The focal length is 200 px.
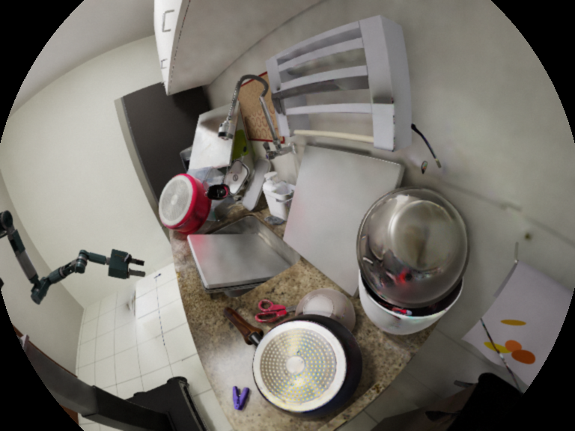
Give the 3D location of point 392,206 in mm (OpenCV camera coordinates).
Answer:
(179, -15, 316)

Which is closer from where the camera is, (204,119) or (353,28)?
(353,28)

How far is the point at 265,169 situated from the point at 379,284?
768 mm

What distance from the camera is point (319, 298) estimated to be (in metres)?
0.434

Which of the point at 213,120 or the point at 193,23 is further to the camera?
the point at 213,120

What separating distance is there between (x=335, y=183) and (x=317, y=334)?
0.391 m

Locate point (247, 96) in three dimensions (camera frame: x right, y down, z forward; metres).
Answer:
(-0.193, -0.571, 0.856)

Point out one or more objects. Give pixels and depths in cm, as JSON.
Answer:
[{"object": "steel mixing bowl", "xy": [429, 234], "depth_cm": 26.6}, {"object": "baking tray", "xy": [245, 259], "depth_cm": 77.1}, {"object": "black saucepan", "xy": [317, 381], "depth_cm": 27.2}, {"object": "purple clip", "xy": [237, 401], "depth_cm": 29.3}, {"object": "red pot", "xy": [180, 197], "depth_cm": 84.9}, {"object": "white wall rack", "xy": [285, 96], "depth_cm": 50.0}]

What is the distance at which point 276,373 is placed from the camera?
0.308 m

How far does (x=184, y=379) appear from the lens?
0.972 meters

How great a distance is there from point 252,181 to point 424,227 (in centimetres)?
88.3

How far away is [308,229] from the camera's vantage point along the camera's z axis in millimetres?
647

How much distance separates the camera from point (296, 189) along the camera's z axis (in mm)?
691

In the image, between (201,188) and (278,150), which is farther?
(201,188)

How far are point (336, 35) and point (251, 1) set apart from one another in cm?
22.8

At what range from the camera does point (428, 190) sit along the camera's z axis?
1.167ft

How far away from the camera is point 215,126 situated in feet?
3.251

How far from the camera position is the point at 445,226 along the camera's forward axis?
25.7cm
